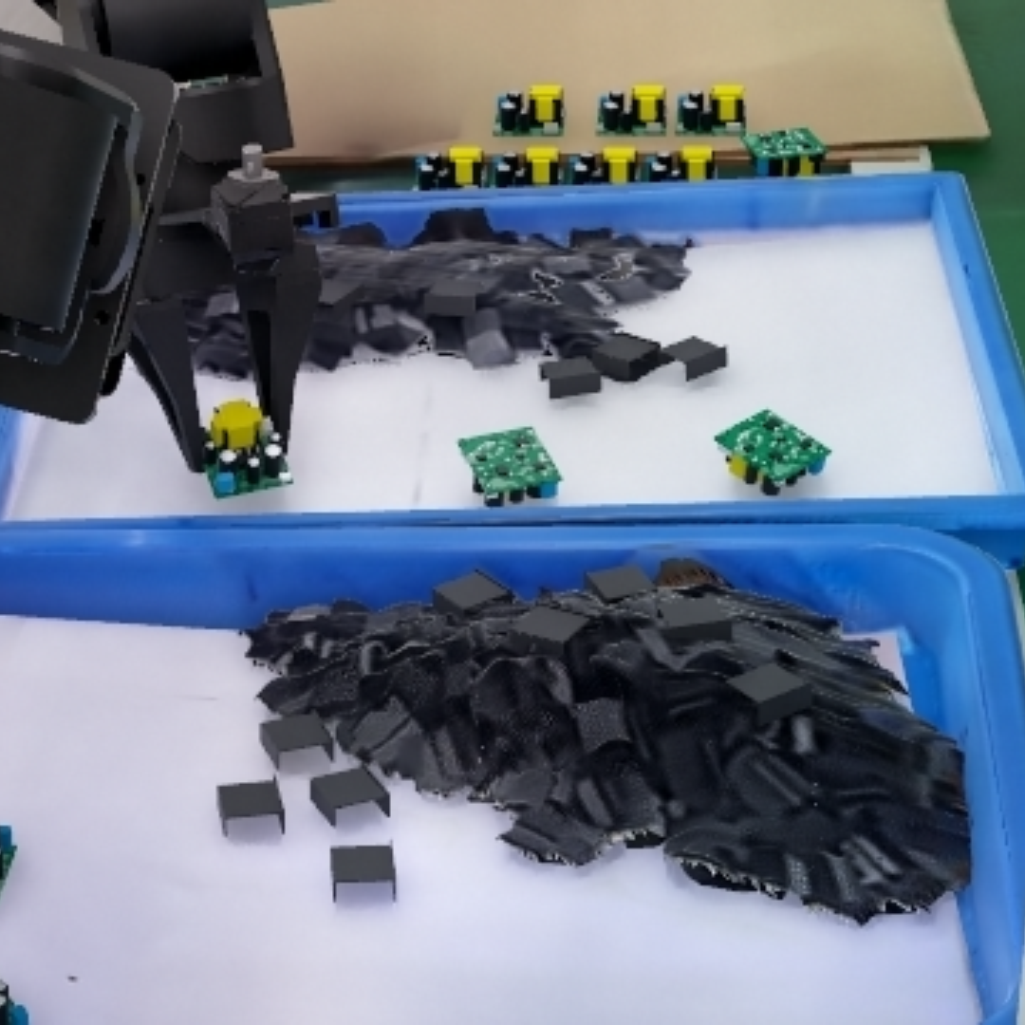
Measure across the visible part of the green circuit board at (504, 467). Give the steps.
Actual size ≈ 3.3 cm
Edge pixels: (472, 474), (552, 459)
Size in the image = √((552 − 472)² + (474 − 459)²) = 81 px
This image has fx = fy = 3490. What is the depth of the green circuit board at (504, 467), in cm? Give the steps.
Depth = focal length × actual size / size in the image = 3490 × 3.3 / 81 = 142.2 cm
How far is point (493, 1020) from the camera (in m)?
1.09
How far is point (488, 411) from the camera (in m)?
1.48
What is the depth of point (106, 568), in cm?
131.6
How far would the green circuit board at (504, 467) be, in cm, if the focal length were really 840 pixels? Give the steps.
Depth = focal length × actual size / size in the image = 840 × 3.3 / 81 = 34.2 cm
